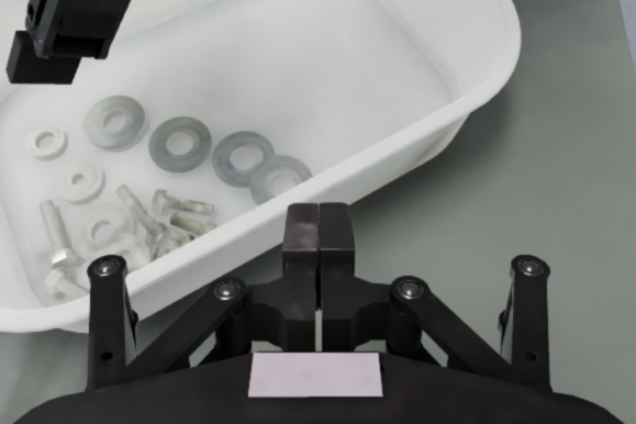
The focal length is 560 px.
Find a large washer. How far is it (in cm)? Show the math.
Position in the image: (176, 163)
Endpoints: (158, 166), (202, 123)
Size in pixels = √((202 - 158)² + (166 - 123)²) = 62 px
Actual size ≈ 2.9 cm
Distance from the camera = focal length · actual size / size in pixels = 560 · 2.9 / 62 = 26.2 cm
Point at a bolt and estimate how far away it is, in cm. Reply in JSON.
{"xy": [58, 276], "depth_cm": 22.4}
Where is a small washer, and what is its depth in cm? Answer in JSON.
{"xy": [98, 211], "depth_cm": 24.6}
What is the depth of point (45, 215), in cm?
24.1
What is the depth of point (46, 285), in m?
0.223
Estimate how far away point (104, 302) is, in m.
0.106
